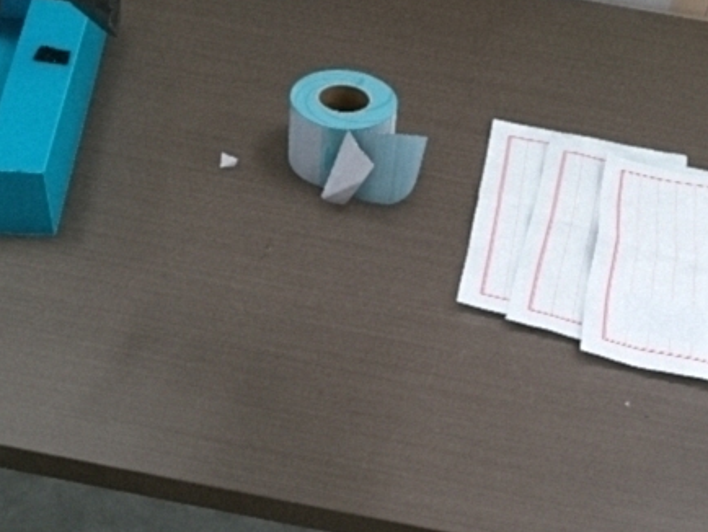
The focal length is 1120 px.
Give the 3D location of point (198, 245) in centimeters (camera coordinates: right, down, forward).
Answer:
(-11.8, -1.5, 86.6)

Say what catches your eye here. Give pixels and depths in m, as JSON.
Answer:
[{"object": "loose label", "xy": [358, 165], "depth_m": 0.881}, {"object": "light blue label roll", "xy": [356, 110], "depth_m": 0.949}]

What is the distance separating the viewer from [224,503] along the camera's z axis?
0.705 metres

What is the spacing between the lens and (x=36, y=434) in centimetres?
71.9

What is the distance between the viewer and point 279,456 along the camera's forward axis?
717 mm

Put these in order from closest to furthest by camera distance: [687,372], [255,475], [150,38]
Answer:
[255,475], [687,372], [150,38]

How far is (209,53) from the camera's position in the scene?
1075 millimetres

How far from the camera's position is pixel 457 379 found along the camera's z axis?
2.546 feet

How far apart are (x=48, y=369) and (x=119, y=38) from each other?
1.408ft

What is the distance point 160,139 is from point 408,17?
1.068ft

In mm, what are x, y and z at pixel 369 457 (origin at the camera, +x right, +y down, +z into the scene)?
(10, 123, 720)

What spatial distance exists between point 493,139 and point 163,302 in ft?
1.126

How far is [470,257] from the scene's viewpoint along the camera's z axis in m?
0.873

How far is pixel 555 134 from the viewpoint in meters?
1.004

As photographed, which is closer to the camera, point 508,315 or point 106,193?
point 508,315

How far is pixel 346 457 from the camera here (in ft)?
2.358

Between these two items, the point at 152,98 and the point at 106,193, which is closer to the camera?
the point at 106,193

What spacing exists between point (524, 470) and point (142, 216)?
1.197ft
